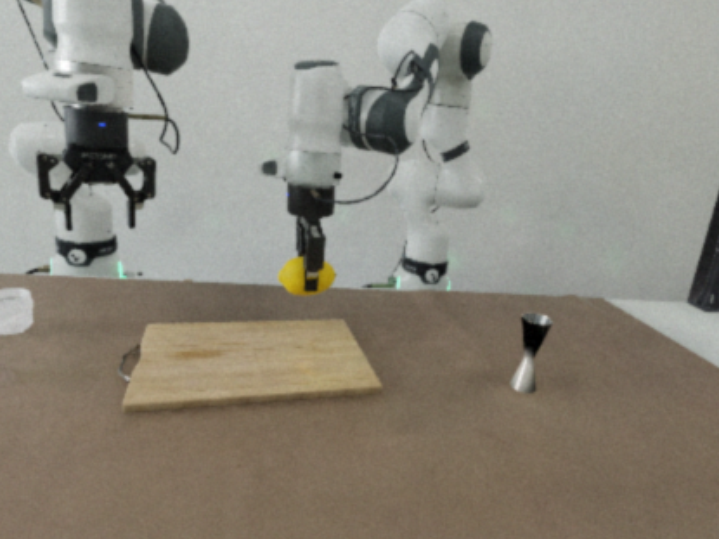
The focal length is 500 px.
Q1. For this image, determine the depth of the wooden cutting board at (x=189, y=357).
A. 0.737 m
B. 2.558 m
C. 1.373 m
A1. A.

Q2. Does the camera see point (x=61, y=531) from a shorter distance than the clear glass at (x=16, y=314)?
A. Yes
B. No
A2. A.

Q3. Does the yellow lemon at (x=293, y=278) lie farther from the camera than point (x=84, y=129)?
A. No
B. Yes
A3. B.

Q4. Estimate the camera's range to point (x=376, y=432).
A. 0.353 m
B. 0.624 m
A4. B.

Q5. Depth of the metal jigger at (x=531, y=330) from the viewer?
A. 1.302 m
B. 0.722 m
A5. B.

Q6. Range to point (x=168, y=359)?
A. 0.728 m
B. 0.379 m
A6. A.

Q7. Which of the two, point (x=21, y=344) or point (x=272, y=420), is further from the camera?
A. point (x=21, y=344)
B. point (x=272, y=420)
A7. A.

Q8. Compute the depth of point (x=89, y=205) in camera coordinates.
A. 1.118 m
B. 2.202 m
A8. A.

